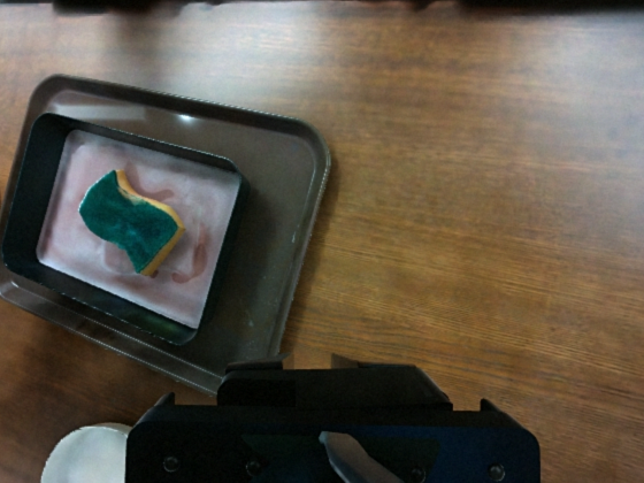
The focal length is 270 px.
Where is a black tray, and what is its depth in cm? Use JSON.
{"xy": [64, 156], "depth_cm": 33.6}
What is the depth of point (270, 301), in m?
0.285
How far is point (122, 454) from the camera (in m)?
0.318
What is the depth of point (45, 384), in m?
0.352
